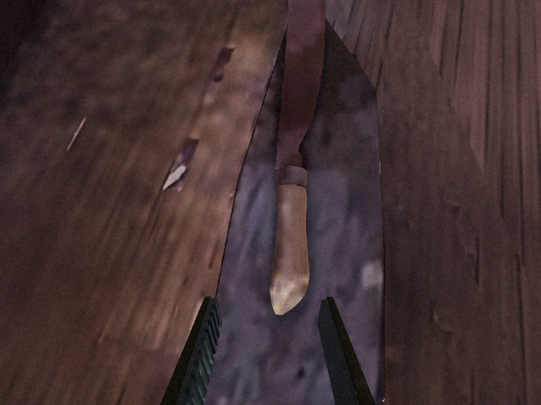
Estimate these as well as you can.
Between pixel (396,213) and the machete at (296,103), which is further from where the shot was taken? Pixel (396,213).
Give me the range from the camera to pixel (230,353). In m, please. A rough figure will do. 0.18 m.
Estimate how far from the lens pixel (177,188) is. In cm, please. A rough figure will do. 34 cm.
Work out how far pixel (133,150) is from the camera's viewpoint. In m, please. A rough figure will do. 0.36 m.
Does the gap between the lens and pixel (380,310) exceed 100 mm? Yes.
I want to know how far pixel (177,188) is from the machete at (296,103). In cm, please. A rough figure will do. 26 cm.
